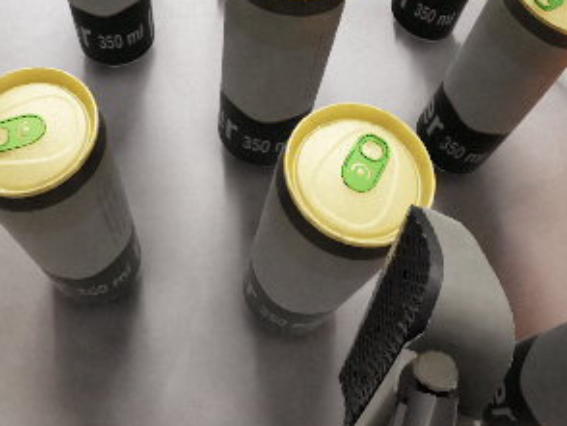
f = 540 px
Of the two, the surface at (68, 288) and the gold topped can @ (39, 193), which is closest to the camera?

gold topped can @ (39, 193)

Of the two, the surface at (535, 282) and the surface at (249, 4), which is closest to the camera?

surface at (249, 4)

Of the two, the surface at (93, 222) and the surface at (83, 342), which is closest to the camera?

surface at (93, 222)

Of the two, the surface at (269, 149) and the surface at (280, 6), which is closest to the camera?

surface at (280, 6)

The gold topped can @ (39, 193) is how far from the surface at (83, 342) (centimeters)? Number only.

15.4

